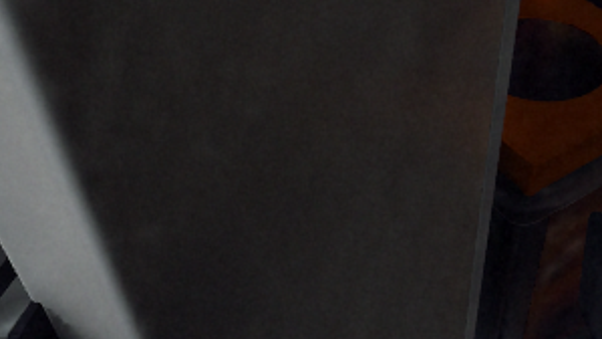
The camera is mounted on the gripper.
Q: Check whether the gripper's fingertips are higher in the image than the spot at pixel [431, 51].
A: No.
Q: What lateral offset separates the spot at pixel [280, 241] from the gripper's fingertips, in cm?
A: About 1.5 centimeters left, I think.
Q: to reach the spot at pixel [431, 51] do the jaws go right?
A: yes
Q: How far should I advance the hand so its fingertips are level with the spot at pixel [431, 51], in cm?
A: 18.6 centimeters.
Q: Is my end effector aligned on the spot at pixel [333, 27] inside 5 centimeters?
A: yes
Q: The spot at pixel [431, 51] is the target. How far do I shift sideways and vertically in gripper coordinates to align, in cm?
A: The gripper should go 3.1 centimeters right and 2.2 centimeters down.
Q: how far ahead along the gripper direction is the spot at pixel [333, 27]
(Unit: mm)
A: Approximately 39 millimeters.
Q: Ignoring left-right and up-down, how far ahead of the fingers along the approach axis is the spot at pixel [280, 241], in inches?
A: 0.4 inches ahead.
